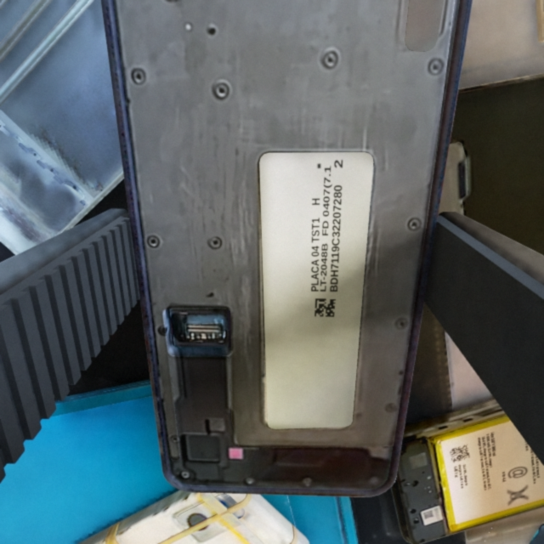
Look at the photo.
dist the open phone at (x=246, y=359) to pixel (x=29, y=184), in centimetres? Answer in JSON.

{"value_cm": 10.6}

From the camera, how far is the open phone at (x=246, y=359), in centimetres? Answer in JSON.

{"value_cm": 10.8}

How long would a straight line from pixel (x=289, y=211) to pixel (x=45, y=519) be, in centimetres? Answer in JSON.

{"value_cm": 20.9}

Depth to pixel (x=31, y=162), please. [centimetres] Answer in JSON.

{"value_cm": 14.6}

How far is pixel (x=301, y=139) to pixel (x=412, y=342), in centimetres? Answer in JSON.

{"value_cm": 5.7}

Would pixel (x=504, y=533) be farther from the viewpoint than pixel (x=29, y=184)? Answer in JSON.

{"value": true}

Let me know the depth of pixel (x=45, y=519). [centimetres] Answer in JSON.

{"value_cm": 20.2}

